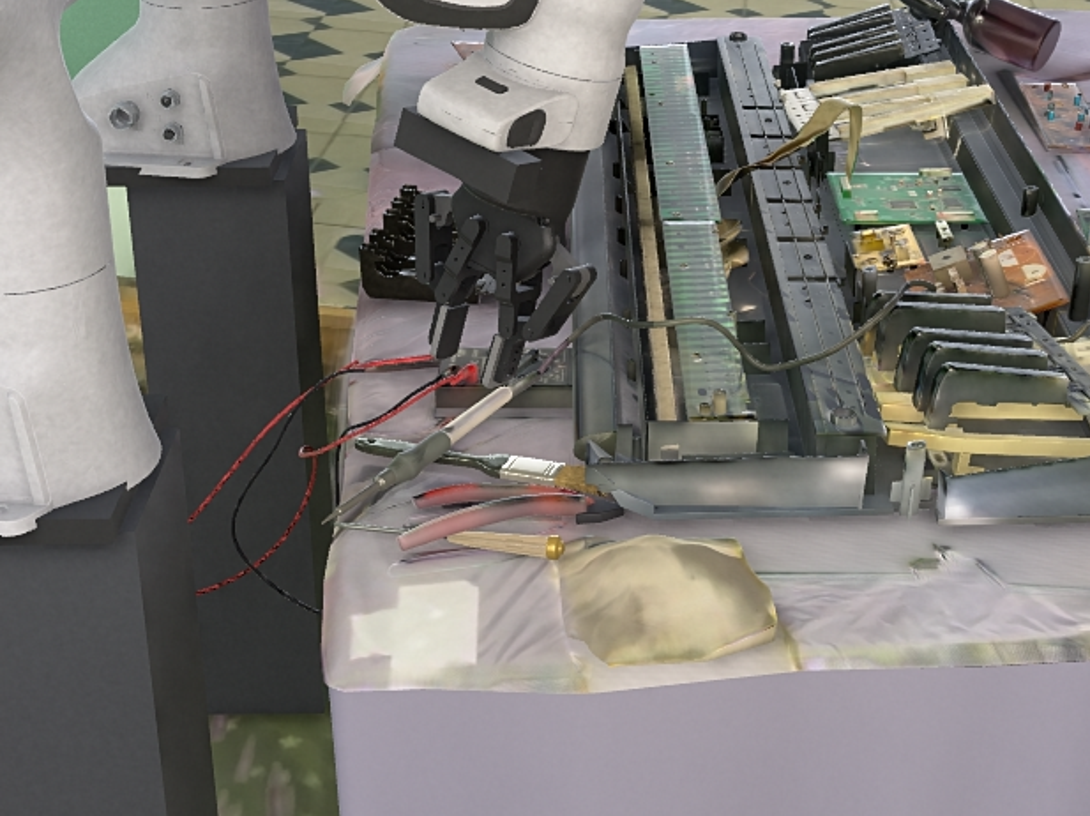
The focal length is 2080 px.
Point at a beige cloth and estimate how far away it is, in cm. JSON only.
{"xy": [718, 617], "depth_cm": 116.9}
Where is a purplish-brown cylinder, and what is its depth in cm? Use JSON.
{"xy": [1025, 46], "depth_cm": 209.4}
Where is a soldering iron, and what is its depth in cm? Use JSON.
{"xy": [492, 403], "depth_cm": 138.4}
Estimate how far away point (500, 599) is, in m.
1.206
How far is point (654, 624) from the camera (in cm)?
117.1
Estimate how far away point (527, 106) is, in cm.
123.4
